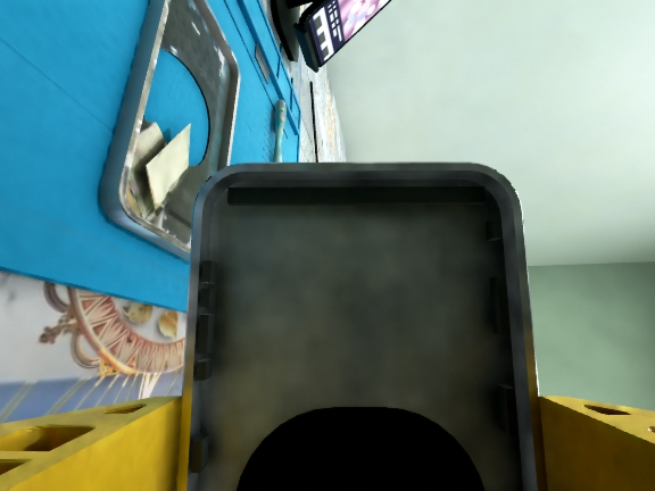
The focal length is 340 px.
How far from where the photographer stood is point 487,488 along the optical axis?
7.4 cm

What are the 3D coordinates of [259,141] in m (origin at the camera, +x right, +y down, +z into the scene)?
(-0.060, -0.092, 0.305)

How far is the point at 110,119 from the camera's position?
13.9 centimetres

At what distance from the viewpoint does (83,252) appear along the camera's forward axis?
124mm

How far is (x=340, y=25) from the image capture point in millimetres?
386

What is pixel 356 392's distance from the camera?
0.254ft

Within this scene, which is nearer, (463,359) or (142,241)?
(463,359)

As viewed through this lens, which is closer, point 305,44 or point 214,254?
point 214,254

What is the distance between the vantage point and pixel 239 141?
0.262 metres

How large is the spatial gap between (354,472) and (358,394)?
0.62 inches

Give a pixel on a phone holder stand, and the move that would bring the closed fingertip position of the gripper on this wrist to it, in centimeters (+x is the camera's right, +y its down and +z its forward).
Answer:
[284, 22], offset (-5.4, -28.9, 30.9)

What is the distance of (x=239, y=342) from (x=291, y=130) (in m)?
0.373

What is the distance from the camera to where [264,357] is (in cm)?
7.9

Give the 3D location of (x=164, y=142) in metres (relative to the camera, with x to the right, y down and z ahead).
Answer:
(-0.080, -0.050, 0.169)

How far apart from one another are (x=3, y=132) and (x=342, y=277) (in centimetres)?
10.7

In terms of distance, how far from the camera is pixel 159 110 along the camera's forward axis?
0.170 metres

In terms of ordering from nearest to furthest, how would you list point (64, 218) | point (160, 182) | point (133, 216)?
point (64, 218)
point (133, 216)
point (160, 182)

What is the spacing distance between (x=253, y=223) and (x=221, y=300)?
0.020 metres
